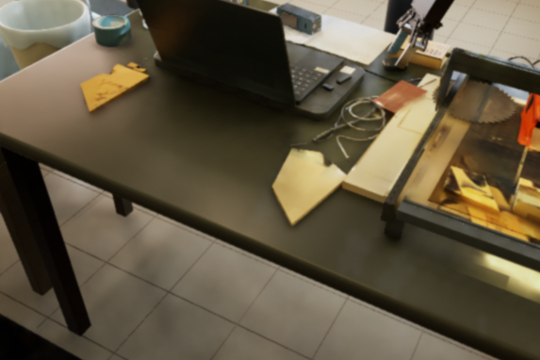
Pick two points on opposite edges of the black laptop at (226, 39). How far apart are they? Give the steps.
Actual size ≈ 43.1 cm
Opposite edges: (140, 10), (330, 75)
Apparent size = sqrt((330 - 140)^2 + (75 - 10)^2) = 201 px
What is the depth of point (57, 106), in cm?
119.8
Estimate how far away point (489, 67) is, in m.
1.091
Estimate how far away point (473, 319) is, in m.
0.831
